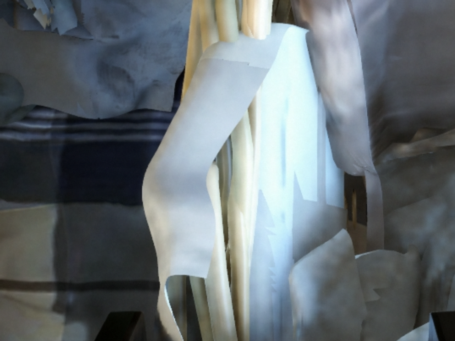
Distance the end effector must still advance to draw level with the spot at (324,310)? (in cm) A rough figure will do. 4 cm
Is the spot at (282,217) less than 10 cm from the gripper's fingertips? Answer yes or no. yes
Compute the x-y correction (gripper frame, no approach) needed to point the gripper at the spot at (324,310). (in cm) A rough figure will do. right: 1 cm / down: 2 cm
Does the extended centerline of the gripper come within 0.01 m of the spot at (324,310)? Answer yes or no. no
